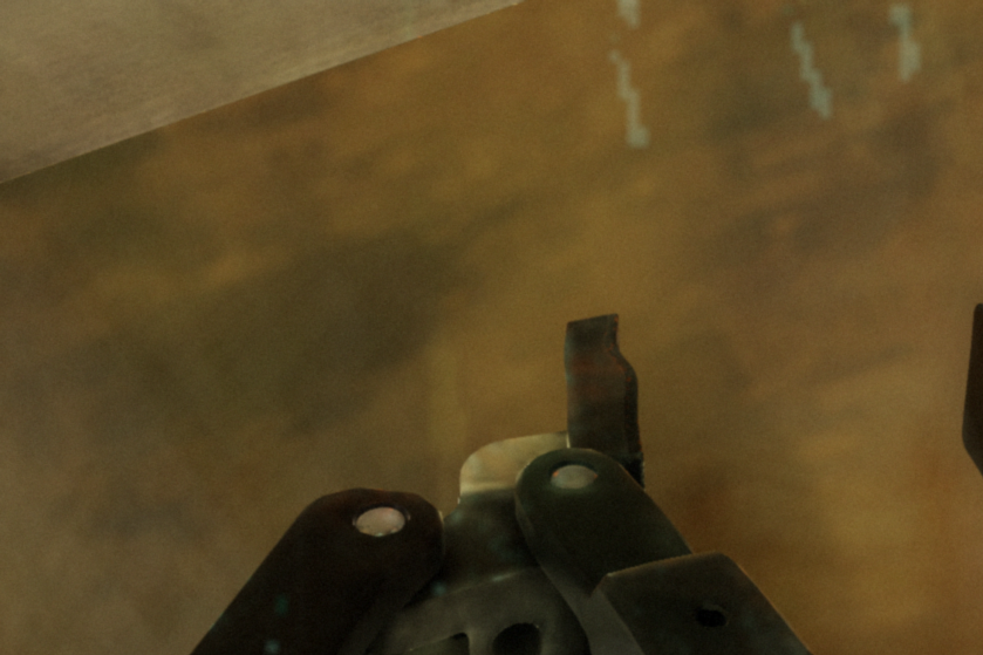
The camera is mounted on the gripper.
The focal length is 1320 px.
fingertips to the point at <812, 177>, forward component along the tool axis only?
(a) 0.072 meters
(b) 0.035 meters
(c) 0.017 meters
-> (a)
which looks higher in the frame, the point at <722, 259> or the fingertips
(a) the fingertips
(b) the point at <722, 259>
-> (b)
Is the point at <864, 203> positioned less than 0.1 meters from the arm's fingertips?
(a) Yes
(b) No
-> (a)
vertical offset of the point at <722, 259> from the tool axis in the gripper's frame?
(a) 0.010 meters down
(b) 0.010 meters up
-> (a)
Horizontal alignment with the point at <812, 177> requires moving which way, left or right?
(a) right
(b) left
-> (a)
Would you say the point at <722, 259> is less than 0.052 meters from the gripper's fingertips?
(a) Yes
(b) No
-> (b)
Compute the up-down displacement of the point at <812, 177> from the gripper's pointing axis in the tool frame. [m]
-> 0.003 meters up
